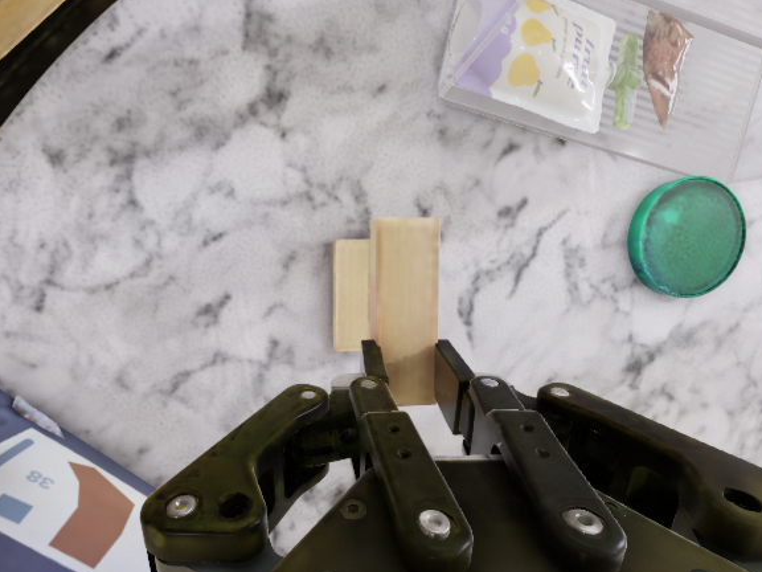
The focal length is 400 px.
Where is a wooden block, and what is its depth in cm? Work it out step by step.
Position in the image: (417, 277)
Edges: (405, 217), (405, 406)
Apparent span = 406 - 217 = 189 px
Actual span: about 7.4 cm
Distance = focal length * actual span / apparent span = 400 * 7.4 / 189 = 15.7 cm
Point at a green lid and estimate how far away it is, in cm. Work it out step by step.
Position in the image: (666, 242)
Edges: (686, 177), (686, 297)
Apparent span = 297 - 177 = 120 px
Actual span: about 8.9 cm
Distance = focal length * actual span / apparent span = 400 * 8.9 / 120 = 29.7 cm
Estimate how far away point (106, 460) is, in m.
0.267
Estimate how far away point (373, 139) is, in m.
0.272
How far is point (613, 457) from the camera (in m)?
0.111
